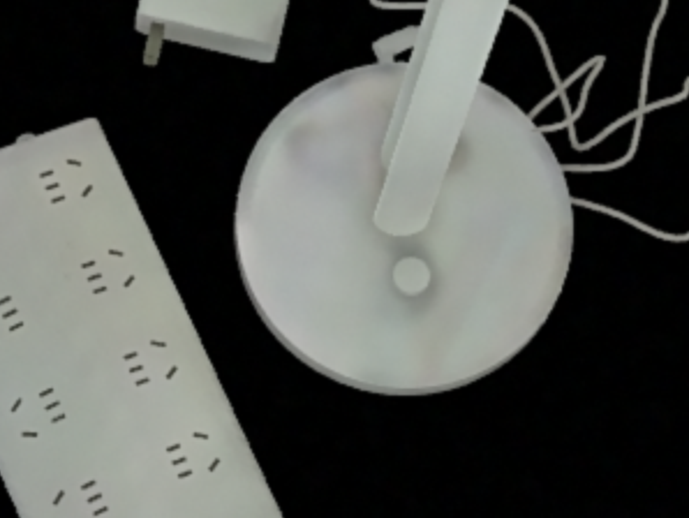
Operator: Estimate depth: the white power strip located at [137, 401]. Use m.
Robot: 2.01 m
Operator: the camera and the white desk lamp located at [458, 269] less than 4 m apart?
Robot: Yes
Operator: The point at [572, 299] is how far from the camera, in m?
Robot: 2.08 m
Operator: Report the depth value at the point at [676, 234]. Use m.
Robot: 2.09 m
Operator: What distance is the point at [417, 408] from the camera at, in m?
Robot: 2.06 m
